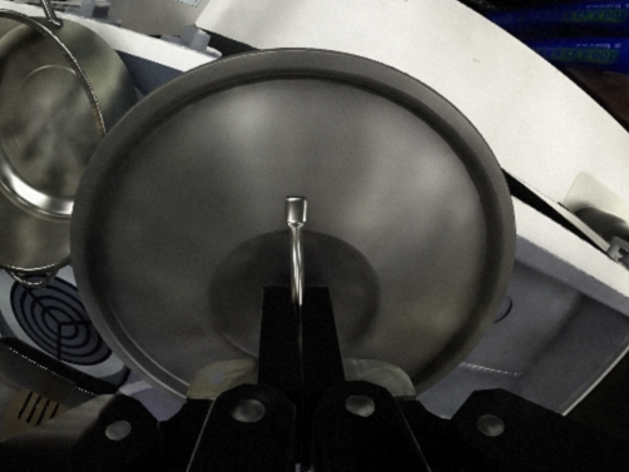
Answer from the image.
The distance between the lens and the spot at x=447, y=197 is 3.5 inches.
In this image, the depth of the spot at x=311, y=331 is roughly 2.8 inches.
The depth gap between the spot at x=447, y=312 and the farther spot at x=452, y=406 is 8.3 inches.
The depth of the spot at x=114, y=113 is 5.1 inches.
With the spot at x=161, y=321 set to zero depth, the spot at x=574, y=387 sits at 8.7 inches.
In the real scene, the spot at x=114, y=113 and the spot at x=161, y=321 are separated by 3.4 inches, point to point.
